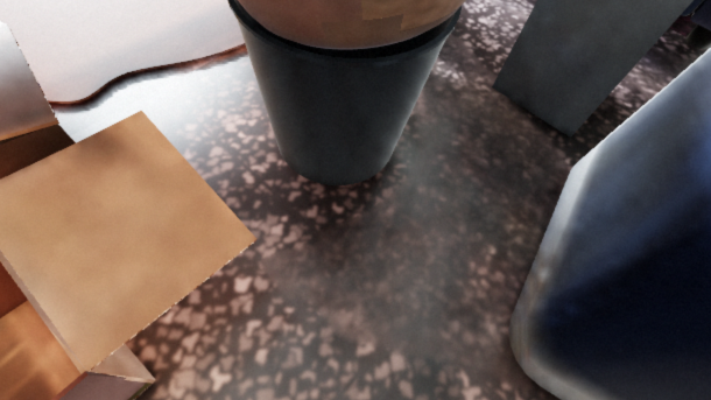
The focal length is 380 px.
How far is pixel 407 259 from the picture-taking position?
1.431 ft

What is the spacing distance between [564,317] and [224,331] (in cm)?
31.8

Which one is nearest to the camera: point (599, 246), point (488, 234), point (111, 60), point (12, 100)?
point (599, 246)

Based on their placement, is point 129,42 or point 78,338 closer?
point 78,338

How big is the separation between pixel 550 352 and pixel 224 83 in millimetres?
525

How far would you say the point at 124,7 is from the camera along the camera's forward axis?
0.602 meters

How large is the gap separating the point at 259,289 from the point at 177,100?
11.87 inches

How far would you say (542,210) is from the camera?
0.487m

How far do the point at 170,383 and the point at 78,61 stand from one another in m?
0.465

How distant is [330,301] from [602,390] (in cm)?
25.7

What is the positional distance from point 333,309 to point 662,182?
1.019ft

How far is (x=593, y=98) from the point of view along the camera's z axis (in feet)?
1.632

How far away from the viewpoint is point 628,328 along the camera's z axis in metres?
0.260

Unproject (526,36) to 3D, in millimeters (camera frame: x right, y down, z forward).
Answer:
(232, -222, 509)

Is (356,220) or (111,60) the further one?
(111,60)

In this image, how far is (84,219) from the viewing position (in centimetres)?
29.1

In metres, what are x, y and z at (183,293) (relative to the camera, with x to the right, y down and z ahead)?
(-0.131, 0.071, 0.286)

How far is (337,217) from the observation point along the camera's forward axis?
0.456 meters

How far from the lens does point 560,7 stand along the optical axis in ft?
1.506

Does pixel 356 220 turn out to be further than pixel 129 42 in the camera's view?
No

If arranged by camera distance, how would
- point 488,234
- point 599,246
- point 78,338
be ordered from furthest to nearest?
point 488,234, point 599,246, point 78,338

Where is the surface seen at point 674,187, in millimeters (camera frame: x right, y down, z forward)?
(229, -9, 268)

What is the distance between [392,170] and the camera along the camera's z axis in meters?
0.498
